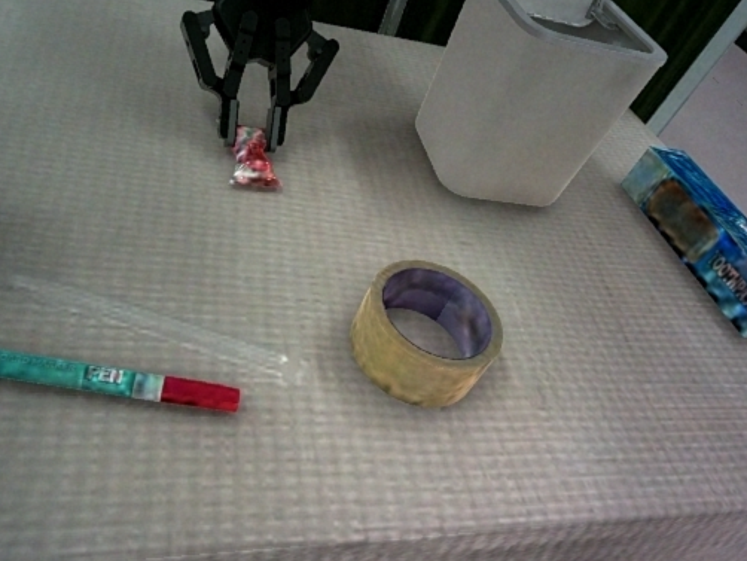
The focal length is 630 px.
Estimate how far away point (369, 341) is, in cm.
39.9
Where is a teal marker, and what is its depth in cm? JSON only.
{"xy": [95, 375], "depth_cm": 34.1}
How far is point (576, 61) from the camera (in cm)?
48.7
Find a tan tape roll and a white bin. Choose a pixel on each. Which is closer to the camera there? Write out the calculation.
Tan tape roll: at (396, 356), depth ≈ 38.3 cm
White bin: at (533, 82), depth ≈ 49.6 cm
Comparison: 38.3 < 49.6
Closer to the camera: tan tape roll
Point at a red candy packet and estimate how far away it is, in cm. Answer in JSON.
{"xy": [261, 173], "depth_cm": 51.4}
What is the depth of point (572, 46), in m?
0.475
